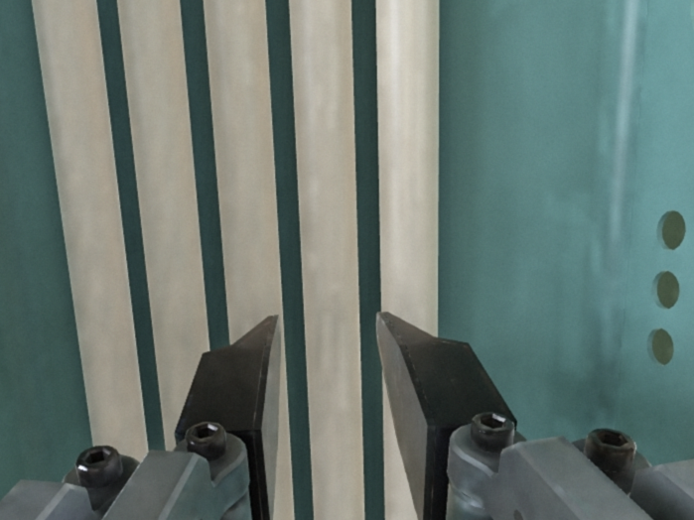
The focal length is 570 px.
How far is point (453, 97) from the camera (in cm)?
16.0
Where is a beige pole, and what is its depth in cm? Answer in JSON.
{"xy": [74, 12], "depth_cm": 14.4}
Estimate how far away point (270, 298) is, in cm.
15.8
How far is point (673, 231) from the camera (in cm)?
16.2
